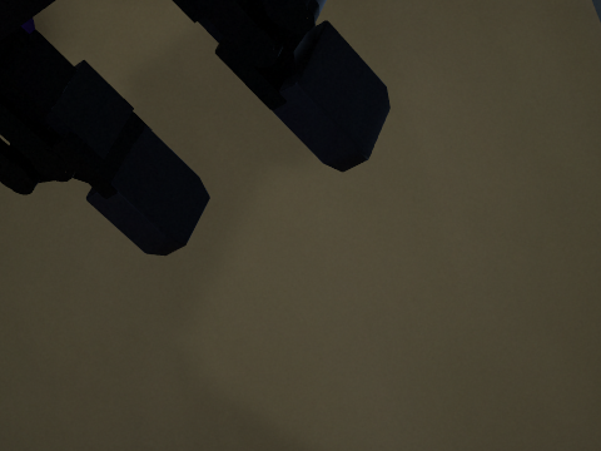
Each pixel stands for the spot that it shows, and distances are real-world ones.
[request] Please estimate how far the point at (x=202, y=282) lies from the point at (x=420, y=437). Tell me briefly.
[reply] Around 7.8 centimeters, point to point.
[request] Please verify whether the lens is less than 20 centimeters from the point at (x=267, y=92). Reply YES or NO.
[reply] NO
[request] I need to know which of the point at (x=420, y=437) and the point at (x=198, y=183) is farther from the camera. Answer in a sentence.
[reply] The more distant is the point at (x=420, y=437).
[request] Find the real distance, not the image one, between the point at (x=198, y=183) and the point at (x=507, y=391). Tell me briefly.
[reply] Close to 19.3 centimeters.
